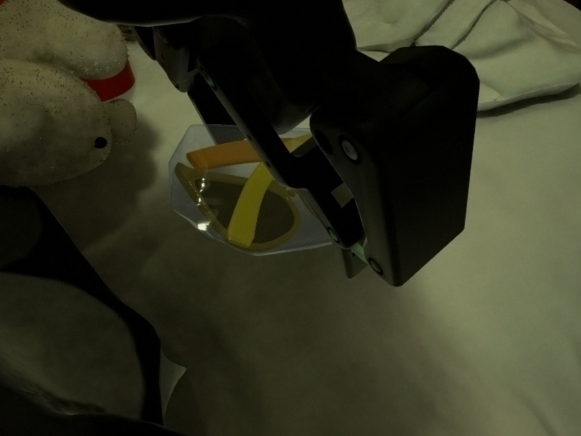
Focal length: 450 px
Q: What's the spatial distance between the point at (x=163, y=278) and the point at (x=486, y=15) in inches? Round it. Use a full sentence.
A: A string stretched from the point at (x=163, y=278) to the point at (x=486, y=15) would measure 11 inches.
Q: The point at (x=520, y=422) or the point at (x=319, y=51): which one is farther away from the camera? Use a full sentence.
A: Seen from the camera, of the point at (x=520, y=422) and the point at (x=319, y=51) the further one is the point at (x=520, y=422).
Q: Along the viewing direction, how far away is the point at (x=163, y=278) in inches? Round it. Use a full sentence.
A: The point at (x=163, y=278) has a depth from the camera of 9 inches.
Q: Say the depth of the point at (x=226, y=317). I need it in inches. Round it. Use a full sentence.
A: The camera depth at the point at (x=226, y=317) is 9 inches.
